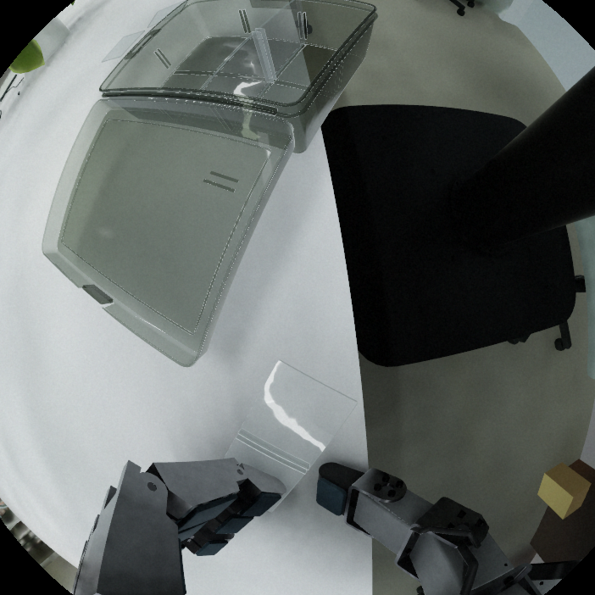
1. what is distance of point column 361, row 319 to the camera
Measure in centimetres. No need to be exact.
46 cm
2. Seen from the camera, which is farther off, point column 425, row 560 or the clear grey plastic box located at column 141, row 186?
the clear grey plastic box located at column 141, row 186
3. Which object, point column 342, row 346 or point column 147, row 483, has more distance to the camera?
point column 342, row 346
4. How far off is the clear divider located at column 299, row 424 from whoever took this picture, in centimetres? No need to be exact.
13 cm
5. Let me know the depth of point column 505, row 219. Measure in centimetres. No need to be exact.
31 cm
